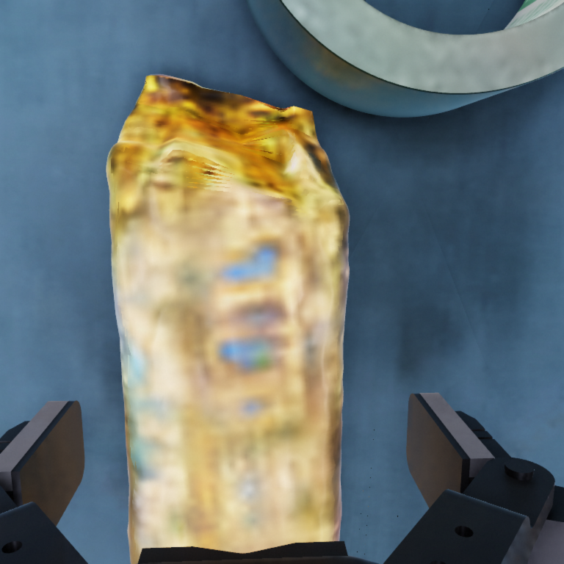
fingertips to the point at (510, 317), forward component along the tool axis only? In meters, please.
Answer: ~0.025 m
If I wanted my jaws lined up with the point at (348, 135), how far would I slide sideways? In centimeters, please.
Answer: right by 3.0 cm
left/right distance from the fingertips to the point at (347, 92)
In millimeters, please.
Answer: right by 26 mm
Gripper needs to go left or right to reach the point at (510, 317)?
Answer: right
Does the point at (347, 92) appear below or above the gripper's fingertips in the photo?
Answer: above
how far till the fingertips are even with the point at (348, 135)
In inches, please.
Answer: ~1.0 in
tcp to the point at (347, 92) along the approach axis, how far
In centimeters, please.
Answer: ~0.5 cm
